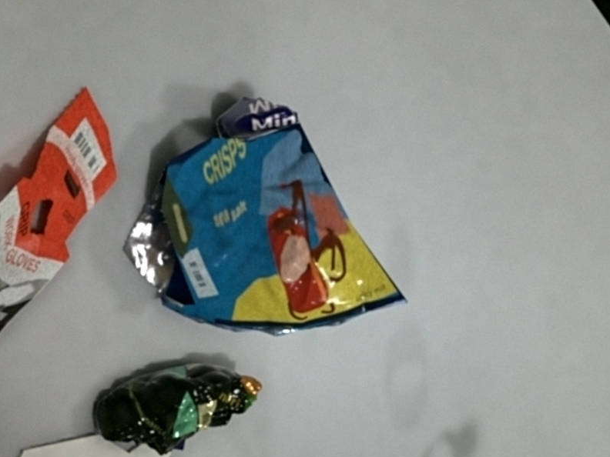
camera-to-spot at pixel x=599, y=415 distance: 1233 millimeters
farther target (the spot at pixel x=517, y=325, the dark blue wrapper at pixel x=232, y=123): the spot at pixel x=517, y=325
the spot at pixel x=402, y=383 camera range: 947 millimeters
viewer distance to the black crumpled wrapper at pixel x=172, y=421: 699 millimeters
